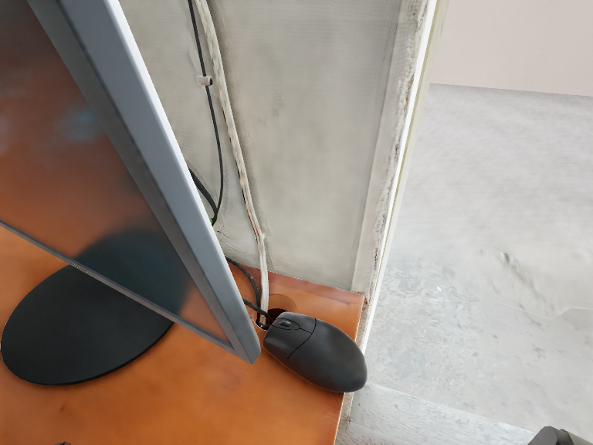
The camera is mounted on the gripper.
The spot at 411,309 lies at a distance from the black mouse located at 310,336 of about 113 cm.
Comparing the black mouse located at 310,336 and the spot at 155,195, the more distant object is the black mouse located at 310,336.
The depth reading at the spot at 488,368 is 111 cm.
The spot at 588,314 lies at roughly 130 cm from the camera.
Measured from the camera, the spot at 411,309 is 131 cm away.
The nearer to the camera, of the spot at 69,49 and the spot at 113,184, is the spot at 69,49.
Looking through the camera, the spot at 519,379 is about 107 cm away.
